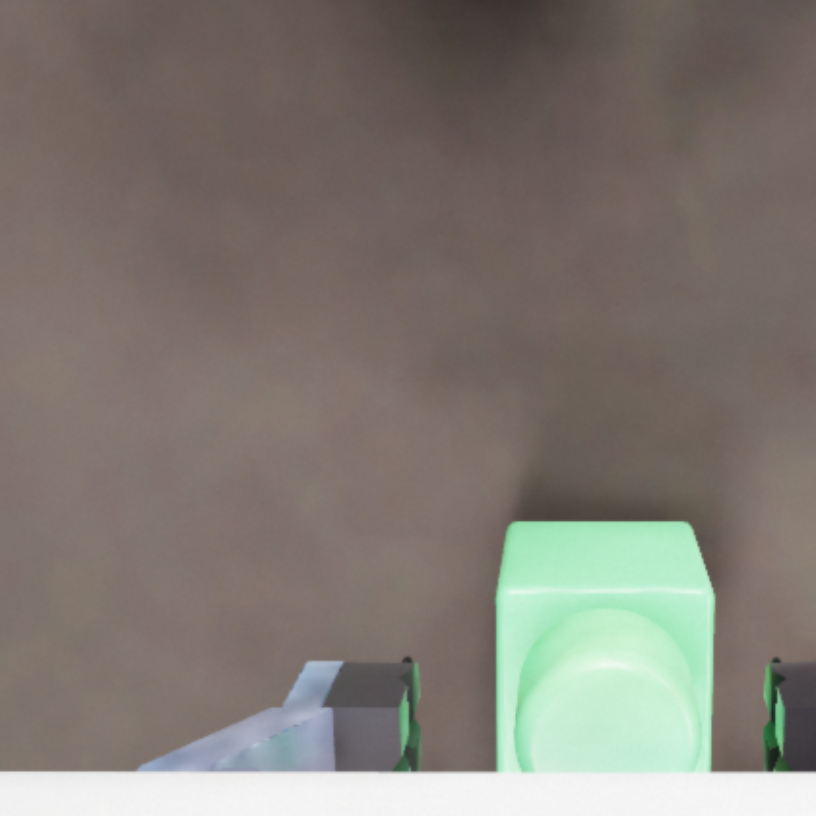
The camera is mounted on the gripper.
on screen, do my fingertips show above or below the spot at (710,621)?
Below.
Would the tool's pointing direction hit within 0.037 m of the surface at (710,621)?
Yep.
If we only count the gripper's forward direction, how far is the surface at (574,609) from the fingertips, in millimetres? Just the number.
13
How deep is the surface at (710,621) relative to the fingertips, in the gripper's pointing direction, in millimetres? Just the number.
13
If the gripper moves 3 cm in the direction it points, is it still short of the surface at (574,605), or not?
Nope.
